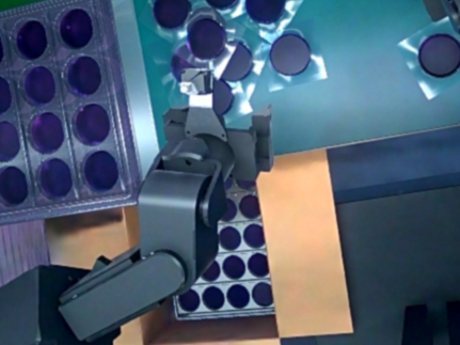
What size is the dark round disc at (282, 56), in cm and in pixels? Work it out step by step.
Actual span ≈ 8.9 cm
Edge pixels: (262, 61), (320, 48)
Span in pixels = √((320 − 262)² + (61 − 48)²) = 59 px
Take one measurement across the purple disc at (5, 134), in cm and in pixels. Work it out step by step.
Actual span ≈ 6.1 cm
Edge pixels: (5, 120), (5, 159)
Span in pixels = 159 − 120 = 39 px
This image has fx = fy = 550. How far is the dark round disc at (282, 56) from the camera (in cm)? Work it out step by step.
Depth = focal length × actual span / span in pixels = 550 × 8.9 / 59 = 83.0 cm
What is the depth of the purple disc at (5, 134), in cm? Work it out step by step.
Depth = focal length × actual span / span in pixels = 550 × 6.1 / 39 = 86.0 cm
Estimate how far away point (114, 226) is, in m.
1.431
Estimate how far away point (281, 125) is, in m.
0.826
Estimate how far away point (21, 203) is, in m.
0.873
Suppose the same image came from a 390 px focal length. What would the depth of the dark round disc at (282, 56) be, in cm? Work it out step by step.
Depth = focal length × actual span / span in pixels = 390 × 8.9 / 59 = 58.8 cm
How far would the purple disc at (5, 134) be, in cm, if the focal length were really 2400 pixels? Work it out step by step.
Depth = focal length × actual span / span in pixels = 2400 × 6.1 / 39 = 375.4 cm
